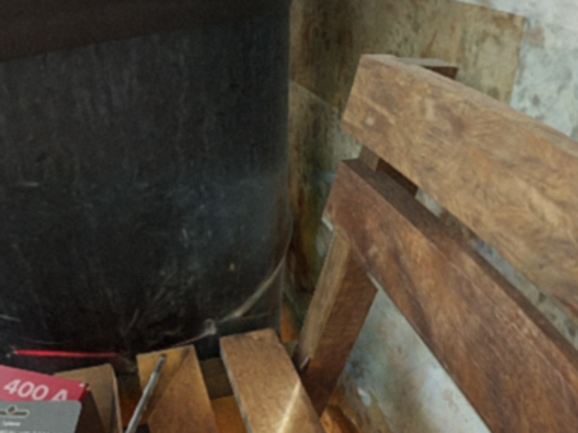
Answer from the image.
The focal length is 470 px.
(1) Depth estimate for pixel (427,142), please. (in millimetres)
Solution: Its depth is about 259mm.
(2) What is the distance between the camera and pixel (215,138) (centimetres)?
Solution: Looks like 38.0cm.
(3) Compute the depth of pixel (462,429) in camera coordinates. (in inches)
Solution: I'd say 15.9in.
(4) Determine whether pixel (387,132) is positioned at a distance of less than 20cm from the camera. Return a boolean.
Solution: False
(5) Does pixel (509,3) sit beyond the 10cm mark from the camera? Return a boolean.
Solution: True
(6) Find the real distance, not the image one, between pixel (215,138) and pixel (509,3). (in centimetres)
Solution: About 25.8cm.
